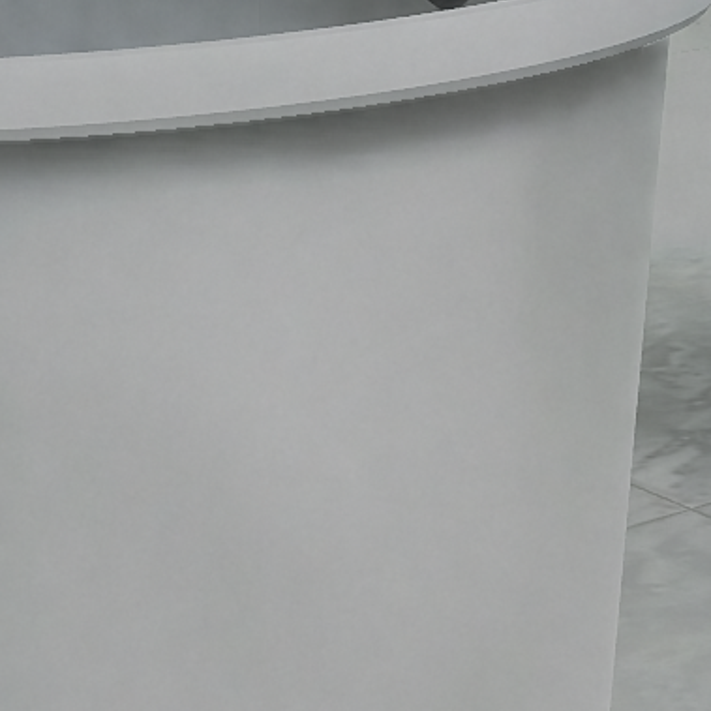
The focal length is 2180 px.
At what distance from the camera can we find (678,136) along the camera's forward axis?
1.453 metres

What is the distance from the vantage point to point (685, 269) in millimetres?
1133

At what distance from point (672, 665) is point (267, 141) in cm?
39.0

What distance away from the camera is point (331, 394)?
1.151ft

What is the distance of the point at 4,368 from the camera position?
34.2 centimetres

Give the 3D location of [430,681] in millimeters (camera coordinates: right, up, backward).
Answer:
(13, -57, -379)

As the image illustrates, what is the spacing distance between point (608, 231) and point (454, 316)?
0.137ft

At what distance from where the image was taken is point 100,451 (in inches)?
13.62

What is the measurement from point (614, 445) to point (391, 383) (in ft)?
0.228

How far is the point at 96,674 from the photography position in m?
0.360

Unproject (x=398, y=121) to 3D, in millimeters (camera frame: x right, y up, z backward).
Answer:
(7, 36, -341)

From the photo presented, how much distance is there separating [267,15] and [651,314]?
0.558m

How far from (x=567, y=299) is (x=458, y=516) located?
1.65 inches

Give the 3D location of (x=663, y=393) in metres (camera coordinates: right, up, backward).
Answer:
(0.131, -0.016, -0.942)

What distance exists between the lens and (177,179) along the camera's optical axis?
33.2 centimetres

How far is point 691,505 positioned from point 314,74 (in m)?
0.517

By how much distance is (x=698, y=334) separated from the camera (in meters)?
1.022

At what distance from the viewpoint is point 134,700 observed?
362 millimetres
